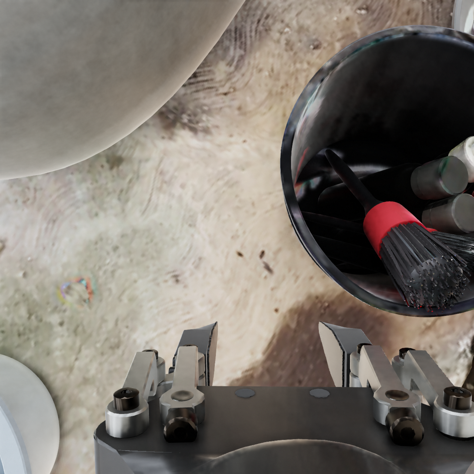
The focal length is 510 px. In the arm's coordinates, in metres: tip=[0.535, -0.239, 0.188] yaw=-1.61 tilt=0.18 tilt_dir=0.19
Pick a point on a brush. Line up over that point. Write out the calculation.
Brush: at (421, 268)
Where the gripper would land: (267, 291)
Gap right in the image ≈ 0.081 m
Gap up in the image ≈ 0.026 m
Image right, in the arm's axes = (cos(yaw), sin(yaw)) = (cos(-1.61), sin(-1.61)) = (-0.039, -0.999)
Image up, in the arm's axes = (-sin(yaw), cos(yaw)) = (0.999, -0.039)
Move = gap right * image right + gap up * image up = 0.081 * (-0.039, -0.999) + 0.026 * (0.999, -0.039) = (0.023, -0.082) m
Goal = tip + move = (0.535, -0.239) + (0.023, -0.082) = (0.558, -0.321) m
Distance to move = sqrt(0.023^2 + (-0.082)^2) = 0.085 m
Already lined up (within 0.02 m)? 0.085 >= 0.02, so no
